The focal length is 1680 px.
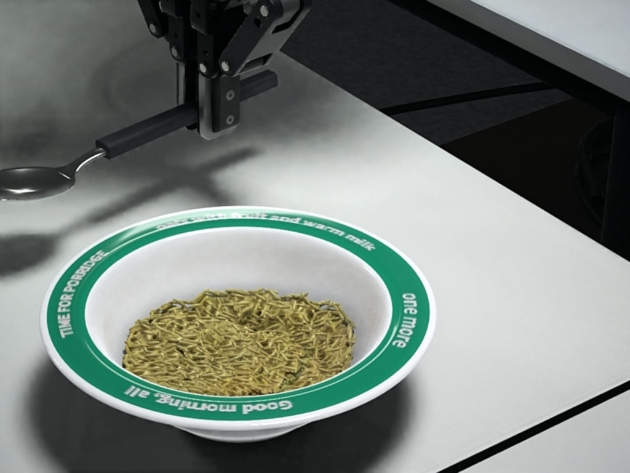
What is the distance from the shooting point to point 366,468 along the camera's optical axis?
0.692 metres

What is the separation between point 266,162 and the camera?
3.008ft

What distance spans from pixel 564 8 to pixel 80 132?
1.037 feet

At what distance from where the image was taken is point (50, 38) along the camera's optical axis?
3.457 feet

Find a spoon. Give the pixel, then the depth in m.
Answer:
[19, 186], 0.817 m

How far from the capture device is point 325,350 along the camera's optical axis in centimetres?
72.7

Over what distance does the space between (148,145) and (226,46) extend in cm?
11.7

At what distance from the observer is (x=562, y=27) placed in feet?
3.349

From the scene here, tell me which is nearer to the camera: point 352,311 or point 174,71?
point 352,311

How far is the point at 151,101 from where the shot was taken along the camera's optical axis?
98.0 cm

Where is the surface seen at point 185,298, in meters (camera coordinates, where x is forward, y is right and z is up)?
(0.761, -0.059, -0.028)

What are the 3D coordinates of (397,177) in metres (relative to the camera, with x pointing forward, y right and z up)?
(0.904, 0.044, 0.032)

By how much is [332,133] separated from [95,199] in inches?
5.78

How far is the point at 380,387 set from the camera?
0.661 m

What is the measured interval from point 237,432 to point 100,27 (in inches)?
17.99

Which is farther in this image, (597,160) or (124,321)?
(597,160)

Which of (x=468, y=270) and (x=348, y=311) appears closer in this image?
(x=348, y=311)

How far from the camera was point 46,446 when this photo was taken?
70.3 centimetres
